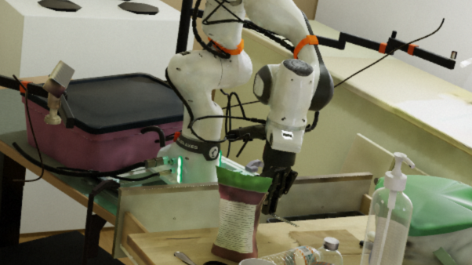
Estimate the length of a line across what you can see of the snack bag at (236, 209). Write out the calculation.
Physical span ≈ 19.1 cm
Opposite edges: (227, 259), (243, 174)
Apparent span = √((243 - 227)² + (259 - 174)²) = 86 px
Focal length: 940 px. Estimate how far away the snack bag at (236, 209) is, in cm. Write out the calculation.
Distance = focal length · physical span / apparent span = 940 · 19.1 / 86 = 208.8 cm
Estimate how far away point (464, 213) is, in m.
1.85
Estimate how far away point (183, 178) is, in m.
2.65
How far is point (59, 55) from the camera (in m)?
3.73
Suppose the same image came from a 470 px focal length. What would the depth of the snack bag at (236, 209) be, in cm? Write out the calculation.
Distance = focal length · physical span / apparent span = 470 · 19.1 / 86 = 104.4 cm
